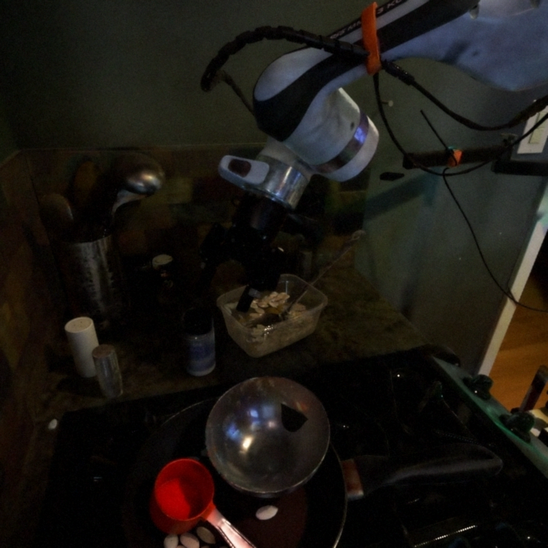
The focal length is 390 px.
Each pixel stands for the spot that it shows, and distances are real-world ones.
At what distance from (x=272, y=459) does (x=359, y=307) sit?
433mm

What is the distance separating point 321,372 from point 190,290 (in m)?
0.348

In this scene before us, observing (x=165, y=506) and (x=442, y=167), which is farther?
(x=442, y=167)

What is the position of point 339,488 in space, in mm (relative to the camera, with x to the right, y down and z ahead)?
(61, 199, 362)

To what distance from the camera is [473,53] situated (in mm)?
356

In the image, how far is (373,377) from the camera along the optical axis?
57.3 cm

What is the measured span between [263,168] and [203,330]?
248 mm

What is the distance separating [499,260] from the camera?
109.2 centimetres

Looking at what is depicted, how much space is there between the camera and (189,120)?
68.7 centimetres

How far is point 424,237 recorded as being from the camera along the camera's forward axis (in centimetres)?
97.4

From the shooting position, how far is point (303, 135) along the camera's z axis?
46.0 centimetres

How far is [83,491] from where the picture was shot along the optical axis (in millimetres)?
439

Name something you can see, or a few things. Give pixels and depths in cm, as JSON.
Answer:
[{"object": "ladle", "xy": [132, 169], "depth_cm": 61.2}, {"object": "stove knob", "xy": [525, 419], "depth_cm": 55.0}, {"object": "grate", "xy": [326, 389], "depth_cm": 51.9}, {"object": "silver metal bowl", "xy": [242, 430], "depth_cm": 42.8}, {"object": "sea salt container", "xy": [195, 347], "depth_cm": 57.7}]

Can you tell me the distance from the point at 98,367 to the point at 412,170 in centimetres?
73.5

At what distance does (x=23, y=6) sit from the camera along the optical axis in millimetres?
553

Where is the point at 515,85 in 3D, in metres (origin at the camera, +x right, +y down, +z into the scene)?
(0.233, -0.182, 0.377)

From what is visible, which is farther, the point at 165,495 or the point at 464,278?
the point at 464,278

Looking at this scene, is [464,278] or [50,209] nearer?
[50,209]
